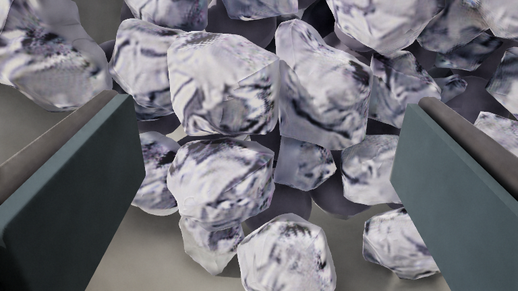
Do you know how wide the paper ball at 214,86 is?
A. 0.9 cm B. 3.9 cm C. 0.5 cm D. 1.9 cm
B
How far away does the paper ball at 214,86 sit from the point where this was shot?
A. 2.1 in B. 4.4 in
B
